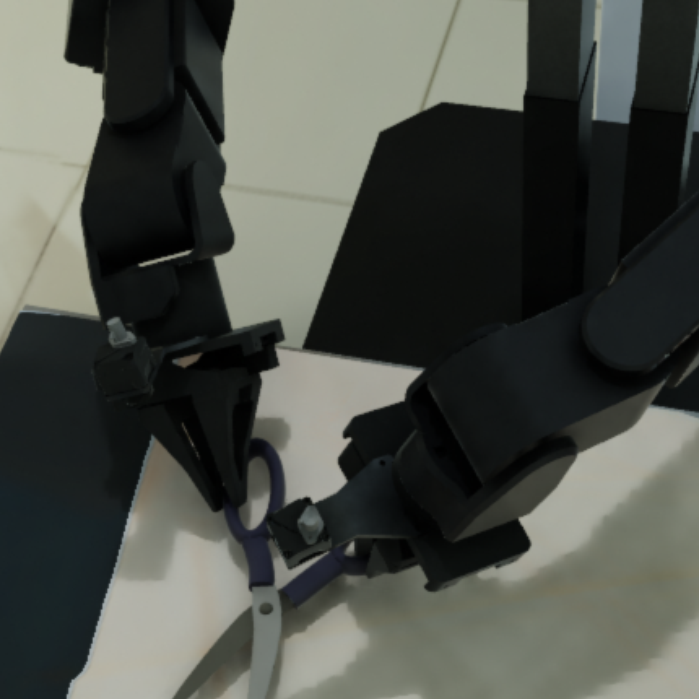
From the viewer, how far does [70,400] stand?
1.05 metres

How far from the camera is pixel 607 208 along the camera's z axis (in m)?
1.84

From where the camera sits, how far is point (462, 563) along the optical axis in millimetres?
829

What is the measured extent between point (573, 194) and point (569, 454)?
0.80 metres

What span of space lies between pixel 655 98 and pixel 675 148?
5.8 cm

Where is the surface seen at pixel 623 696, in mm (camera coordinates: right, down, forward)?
(153, 193, 889)

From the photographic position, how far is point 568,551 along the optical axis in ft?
3.12

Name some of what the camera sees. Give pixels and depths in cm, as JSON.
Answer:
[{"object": "purple handled scissors", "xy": [256, 616], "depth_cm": 91.2}]

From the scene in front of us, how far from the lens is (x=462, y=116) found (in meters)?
1.95

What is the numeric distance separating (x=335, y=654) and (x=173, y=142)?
0.31 m

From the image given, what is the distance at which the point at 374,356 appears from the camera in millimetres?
1739

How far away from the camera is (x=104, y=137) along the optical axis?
37.92 inches

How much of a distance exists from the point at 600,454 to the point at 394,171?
0.96 metres

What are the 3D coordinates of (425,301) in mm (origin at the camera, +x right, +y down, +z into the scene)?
(82, -52, 1781)

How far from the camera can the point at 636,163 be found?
148.7 centimetres
